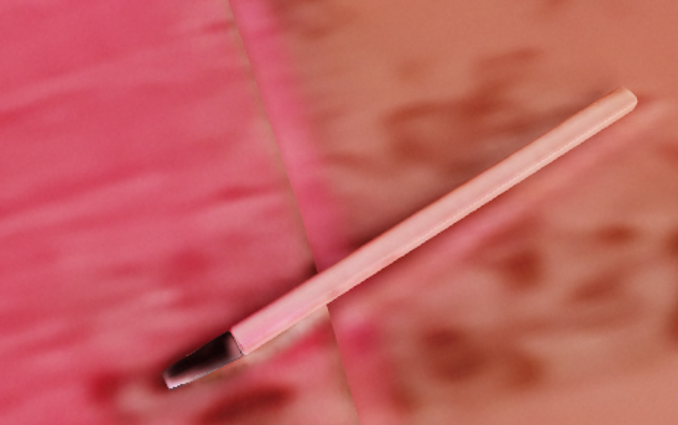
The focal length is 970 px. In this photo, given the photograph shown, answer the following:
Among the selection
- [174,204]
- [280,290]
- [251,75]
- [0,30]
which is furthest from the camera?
[0,30]

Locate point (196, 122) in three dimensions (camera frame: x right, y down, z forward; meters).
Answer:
(-0.043, -0.027, 0.300)

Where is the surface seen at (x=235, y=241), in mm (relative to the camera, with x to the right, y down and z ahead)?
(-29, 8, 275)

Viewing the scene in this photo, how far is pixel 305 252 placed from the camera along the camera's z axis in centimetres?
26.9

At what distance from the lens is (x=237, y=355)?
0.249 m

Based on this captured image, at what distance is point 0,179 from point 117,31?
63 millimetres

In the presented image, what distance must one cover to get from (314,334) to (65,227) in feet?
0.275

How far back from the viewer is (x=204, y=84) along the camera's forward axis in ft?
1.007

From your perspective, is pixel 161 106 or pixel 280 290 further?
pixel 161 106

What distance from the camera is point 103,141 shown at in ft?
0.988

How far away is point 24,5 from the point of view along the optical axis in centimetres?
33.6

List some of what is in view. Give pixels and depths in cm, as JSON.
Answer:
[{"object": "thin stick", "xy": [331, 282], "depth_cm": 25.5}]

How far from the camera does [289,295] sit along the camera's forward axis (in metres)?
0.254

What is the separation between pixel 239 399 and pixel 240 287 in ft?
0.107

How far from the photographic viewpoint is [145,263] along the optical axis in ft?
0.905

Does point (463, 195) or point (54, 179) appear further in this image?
point (54, 179)

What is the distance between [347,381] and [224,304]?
0.042 meters

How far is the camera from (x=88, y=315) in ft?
0.882
